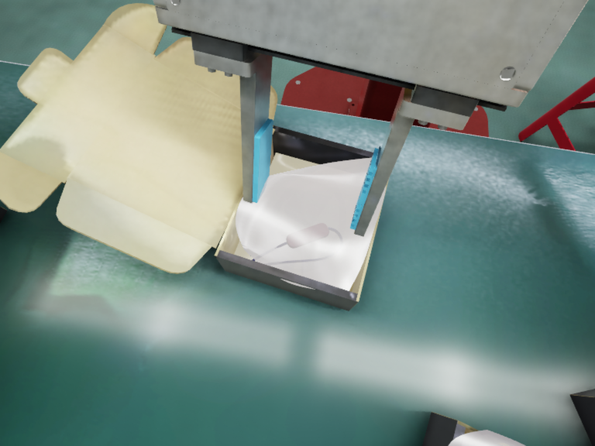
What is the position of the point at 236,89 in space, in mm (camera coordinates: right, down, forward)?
(-41, -91, 228)

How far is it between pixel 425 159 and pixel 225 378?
0.720 feet

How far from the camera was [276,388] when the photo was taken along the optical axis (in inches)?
8.09

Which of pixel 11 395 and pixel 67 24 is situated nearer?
pixel 11 395

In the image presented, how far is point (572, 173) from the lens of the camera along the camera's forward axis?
27.0 cm

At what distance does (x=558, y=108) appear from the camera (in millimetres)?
1048

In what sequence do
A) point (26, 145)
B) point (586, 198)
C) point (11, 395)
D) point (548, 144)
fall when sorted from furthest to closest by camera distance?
point (548, 144), point (586, 198), point (11, 395), point (26, 145)

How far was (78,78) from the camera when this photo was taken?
195 mm

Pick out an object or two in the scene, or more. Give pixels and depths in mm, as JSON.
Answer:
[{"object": "red stool", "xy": [558, 109], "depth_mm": 1048}]

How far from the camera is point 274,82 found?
1286 millimetres

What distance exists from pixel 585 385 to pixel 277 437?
7.57 inches

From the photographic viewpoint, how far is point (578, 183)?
0.266m

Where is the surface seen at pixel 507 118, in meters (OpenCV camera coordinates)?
(0.773, -0.383, 1.235)

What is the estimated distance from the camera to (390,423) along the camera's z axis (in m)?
0.199

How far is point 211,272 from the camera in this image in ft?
0.765

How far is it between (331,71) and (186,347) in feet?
2.765

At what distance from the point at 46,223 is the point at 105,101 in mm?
110

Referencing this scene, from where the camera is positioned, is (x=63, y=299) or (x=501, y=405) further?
(x=63, y=299)
